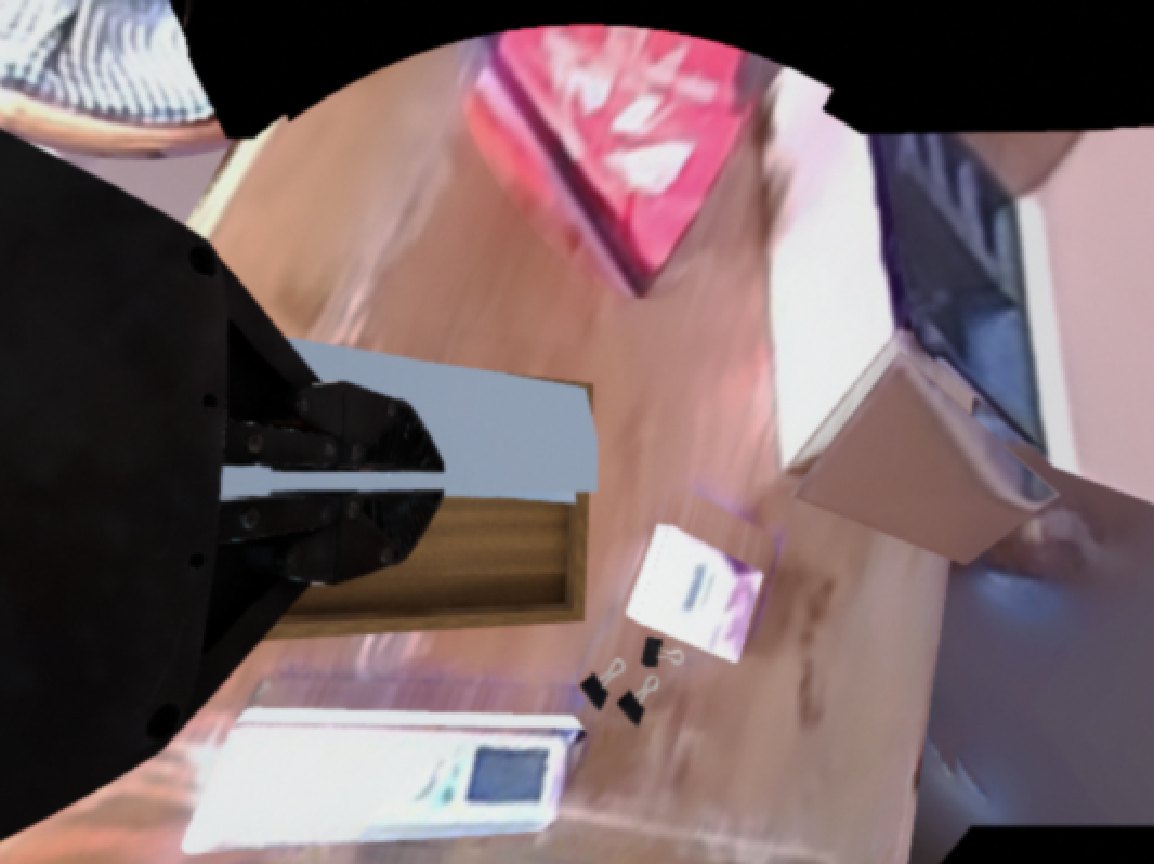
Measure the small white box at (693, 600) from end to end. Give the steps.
Actual size ≈ 7.2 cm
Opposite edges: (678, 638), (716, 548)
Apparent size = √((716 − 678)² + (638 − 548)²) = 98 px
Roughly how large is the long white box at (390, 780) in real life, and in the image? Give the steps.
Actual size ≈ 19.8 cm
Opposite edges: (208, 780), (568, 780)
Apparent size = 568 − 208 = 360 px
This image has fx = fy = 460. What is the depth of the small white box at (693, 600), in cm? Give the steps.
Depth = focal length × actual size ÷ apparent size = 460 × 7.2 ÷ 98 = 33.8 cm
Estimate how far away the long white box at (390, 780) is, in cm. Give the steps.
Depth = focal length × actual size ÷ apparent size = 460 × 19.8 ÷ 360 = 25.3 cm
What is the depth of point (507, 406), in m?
0.22
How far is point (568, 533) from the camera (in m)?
0.32
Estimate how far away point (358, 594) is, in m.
0.27
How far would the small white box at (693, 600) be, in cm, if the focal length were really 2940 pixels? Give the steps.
Depth = focal length × actual size ÷ apparent size = 2940 × 7.2 ÷ 98 = 216.0 cm
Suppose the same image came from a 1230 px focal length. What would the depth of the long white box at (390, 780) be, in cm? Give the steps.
Depth = focal length × actual size ÷ apparent size = 1230 × 19.8 ÷ 360 = 67.7 cm
